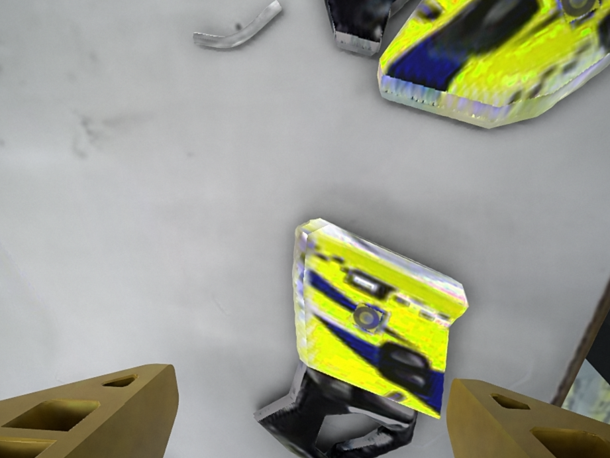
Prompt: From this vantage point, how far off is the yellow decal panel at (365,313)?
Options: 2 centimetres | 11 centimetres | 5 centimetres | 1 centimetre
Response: 11 centimetres

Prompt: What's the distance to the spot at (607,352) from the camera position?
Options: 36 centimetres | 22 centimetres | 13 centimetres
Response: 36 centimetres

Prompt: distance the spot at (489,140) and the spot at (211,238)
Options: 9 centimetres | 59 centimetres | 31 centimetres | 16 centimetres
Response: 9 centimetres

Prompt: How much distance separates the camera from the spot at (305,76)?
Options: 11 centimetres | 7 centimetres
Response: 11 centimetres

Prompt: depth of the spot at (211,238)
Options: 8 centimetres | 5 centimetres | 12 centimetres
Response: 12 centimetres

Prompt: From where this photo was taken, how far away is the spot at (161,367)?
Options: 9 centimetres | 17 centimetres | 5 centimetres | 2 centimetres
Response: 9 centimetres

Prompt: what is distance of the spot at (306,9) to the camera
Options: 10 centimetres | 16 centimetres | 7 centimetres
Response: 10 centimetres

